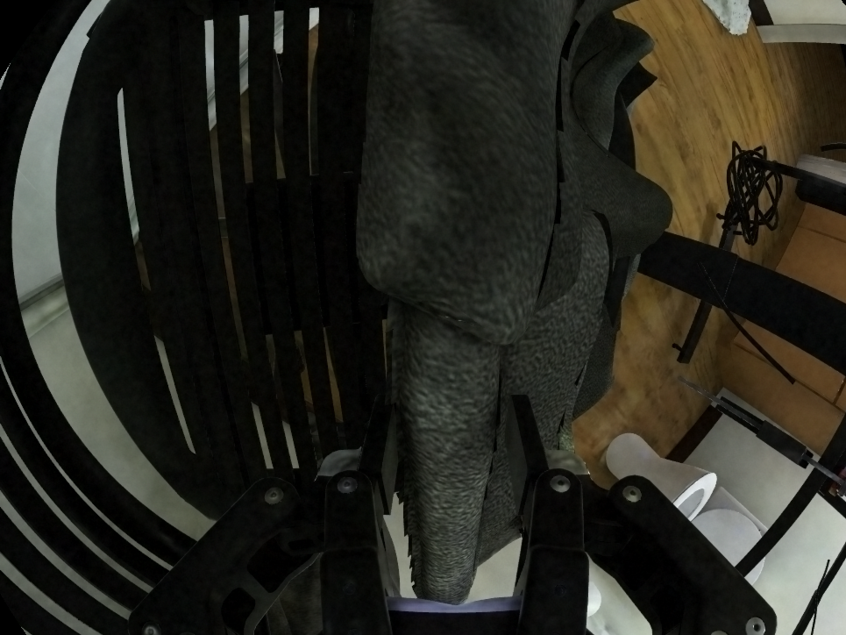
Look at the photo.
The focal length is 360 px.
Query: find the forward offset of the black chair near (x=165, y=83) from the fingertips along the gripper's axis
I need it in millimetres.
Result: 109 millimetres
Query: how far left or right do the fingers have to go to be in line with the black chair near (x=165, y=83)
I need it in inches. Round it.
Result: left: 8 inches
